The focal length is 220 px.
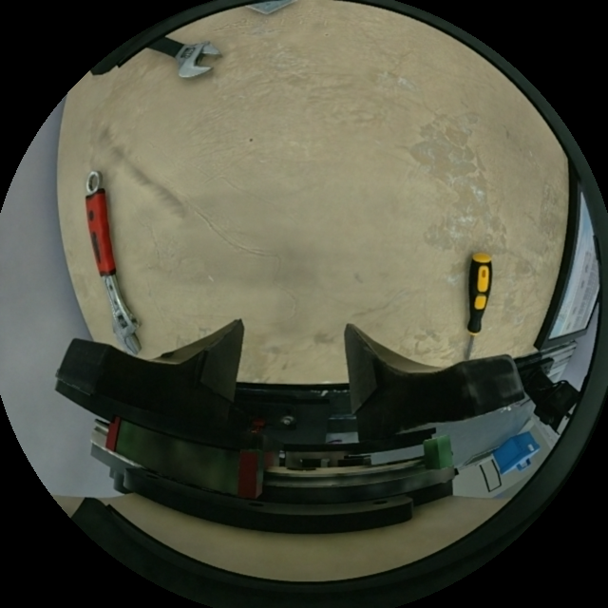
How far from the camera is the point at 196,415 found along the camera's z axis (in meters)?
0.076

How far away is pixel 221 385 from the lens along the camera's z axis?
0.103 metres

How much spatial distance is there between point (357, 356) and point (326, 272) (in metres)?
0.108

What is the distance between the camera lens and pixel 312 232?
0.188 m

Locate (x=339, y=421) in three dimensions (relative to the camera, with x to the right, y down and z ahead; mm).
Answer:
(56, 183, 304)

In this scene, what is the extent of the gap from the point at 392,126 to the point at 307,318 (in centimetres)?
21.0

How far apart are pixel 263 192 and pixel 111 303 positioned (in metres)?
0.241

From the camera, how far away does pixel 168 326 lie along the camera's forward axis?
236 millimetres

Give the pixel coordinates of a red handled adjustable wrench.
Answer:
[98,218]

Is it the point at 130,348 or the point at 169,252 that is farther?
the point at 130,348

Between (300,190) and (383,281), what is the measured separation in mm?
117

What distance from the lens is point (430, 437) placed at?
0.066 metres

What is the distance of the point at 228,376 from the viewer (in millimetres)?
115

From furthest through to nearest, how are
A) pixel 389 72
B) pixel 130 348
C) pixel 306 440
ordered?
pixel 306 440, pixel 130 348, pixel 389 72

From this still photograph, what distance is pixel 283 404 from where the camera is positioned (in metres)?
0.269

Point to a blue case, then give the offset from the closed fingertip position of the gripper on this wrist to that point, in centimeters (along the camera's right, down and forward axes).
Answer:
[499,456], offset (72.8, 55.3, 28.2)

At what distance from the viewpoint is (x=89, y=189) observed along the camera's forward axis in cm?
14.2

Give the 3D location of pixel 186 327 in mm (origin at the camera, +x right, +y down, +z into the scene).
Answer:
(-141, 28, 235)

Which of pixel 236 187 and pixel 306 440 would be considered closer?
pixel 236 187
